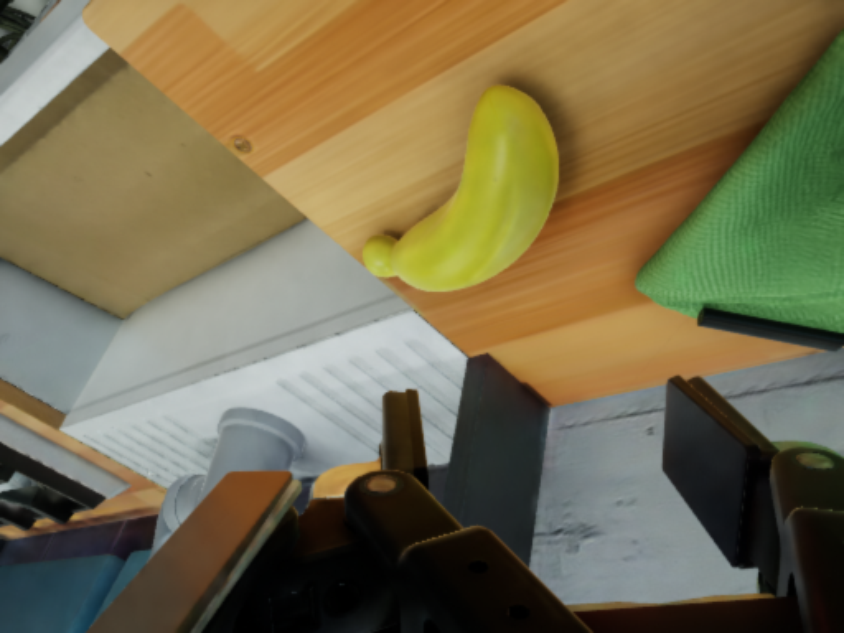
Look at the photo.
The straight-line distance between the gripper tips and the yellow banana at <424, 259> is 10.0 cm.
To bring the tool in line with point <175, 304>, nudge it left.
The gap between the jaw tips and point <597, 56> is about 10.6 cm.
